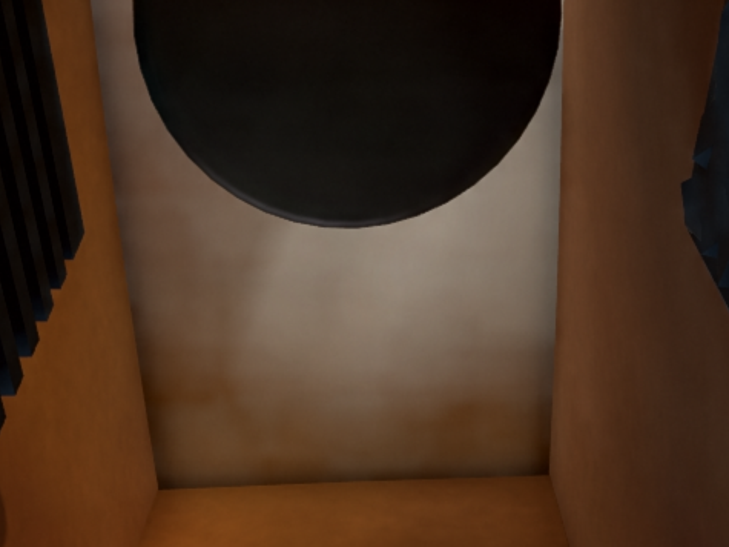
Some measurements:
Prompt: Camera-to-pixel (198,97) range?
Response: 3 in

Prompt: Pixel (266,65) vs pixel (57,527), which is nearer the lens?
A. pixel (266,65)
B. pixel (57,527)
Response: A

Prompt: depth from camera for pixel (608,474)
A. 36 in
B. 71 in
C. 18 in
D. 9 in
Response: D

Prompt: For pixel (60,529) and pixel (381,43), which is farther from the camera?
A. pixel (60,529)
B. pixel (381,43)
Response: A

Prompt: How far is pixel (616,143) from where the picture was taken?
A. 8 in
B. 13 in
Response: A

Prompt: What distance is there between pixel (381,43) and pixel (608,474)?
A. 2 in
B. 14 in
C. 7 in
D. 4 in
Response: C

